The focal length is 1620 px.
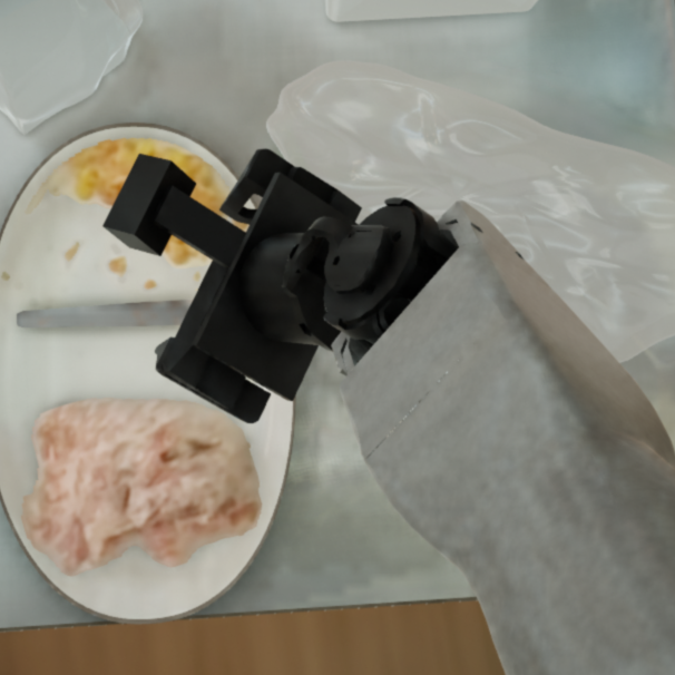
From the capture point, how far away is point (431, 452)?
630 millimetres

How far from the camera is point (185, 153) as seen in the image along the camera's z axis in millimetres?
1043

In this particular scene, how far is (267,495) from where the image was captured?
1011 millimetres

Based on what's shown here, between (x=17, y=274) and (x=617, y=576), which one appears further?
(x=17, y=274)

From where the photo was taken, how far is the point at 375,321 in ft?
2.330

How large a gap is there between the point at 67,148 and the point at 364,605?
349 millimetres

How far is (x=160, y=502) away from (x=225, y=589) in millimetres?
67

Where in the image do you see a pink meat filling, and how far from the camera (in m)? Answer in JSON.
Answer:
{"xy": [169, 477], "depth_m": 1.005}

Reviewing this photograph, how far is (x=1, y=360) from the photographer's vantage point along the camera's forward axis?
1017 millimetres

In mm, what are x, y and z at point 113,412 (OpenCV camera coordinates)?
(-142, 47, 1017)

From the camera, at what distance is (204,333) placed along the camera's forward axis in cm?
82.5

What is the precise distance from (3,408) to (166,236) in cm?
25.8

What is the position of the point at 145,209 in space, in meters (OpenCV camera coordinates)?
(-0.094, -0.063, 0.791)

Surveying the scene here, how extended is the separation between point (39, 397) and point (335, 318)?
1.168 ft

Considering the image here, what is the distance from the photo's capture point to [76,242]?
104.6cm

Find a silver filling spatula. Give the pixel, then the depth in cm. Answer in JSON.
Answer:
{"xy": [156, 310], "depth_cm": 103.7}

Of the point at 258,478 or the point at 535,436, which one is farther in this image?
the point at 258,478

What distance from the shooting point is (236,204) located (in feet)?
3.000
